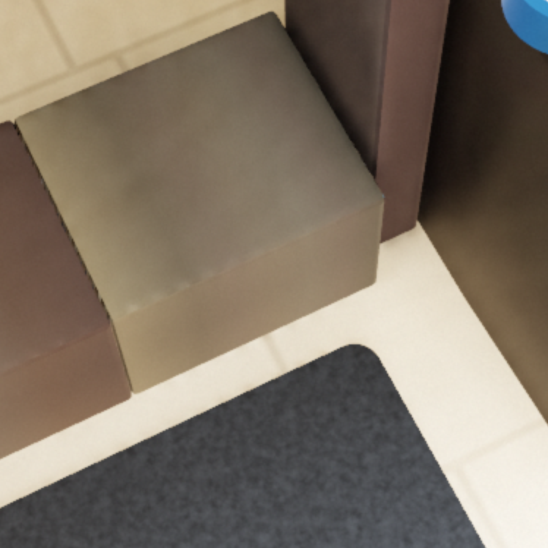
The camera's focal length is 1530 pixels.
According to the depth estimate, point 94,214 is 1.49 m from the camera.
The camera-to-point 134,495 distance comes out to 1.59 m.
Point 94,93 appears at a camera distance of 1.55 m.
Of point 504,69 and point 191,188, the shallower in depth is point 504,69.
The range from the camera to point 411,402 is 1.63 m.
